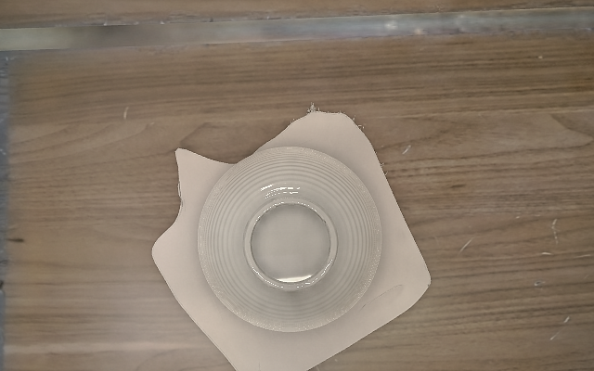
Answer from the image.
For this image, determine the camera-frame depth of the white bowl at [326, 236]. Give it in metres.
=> Looks like 0.251 m.
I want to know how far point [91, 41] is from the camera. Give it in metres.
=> Somewhere near 0.323 m.
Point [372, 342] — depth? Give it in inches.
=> Somewhere near 12.3 in.
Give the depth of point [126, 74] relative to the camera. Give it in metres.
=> I'd say 0.322 m.
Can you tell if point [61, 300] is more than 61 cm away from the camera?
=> nope
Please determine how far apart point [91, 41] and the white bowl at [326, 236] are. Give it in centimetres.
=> It's about 24.6 cm.
